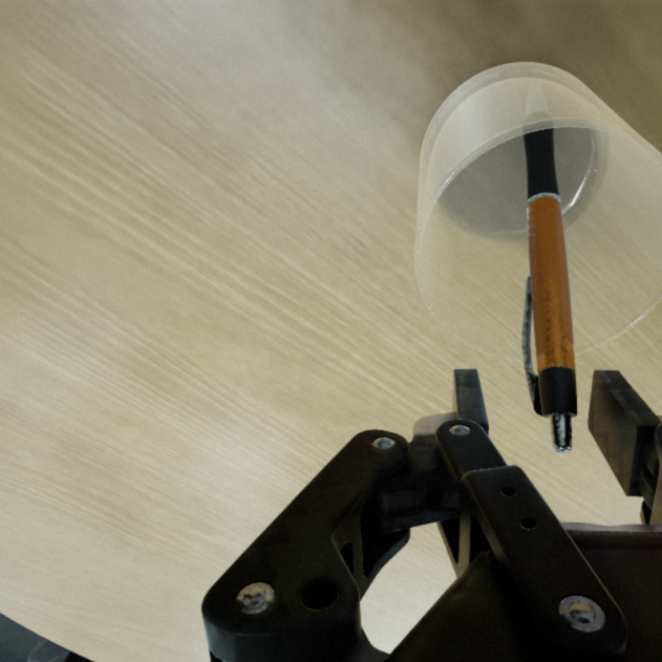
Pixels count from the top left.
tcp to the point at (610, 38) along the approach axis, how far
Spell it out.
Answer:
eight centimetres
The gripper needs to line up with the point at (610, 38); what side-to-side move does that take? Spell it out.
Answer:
right: three centimetres
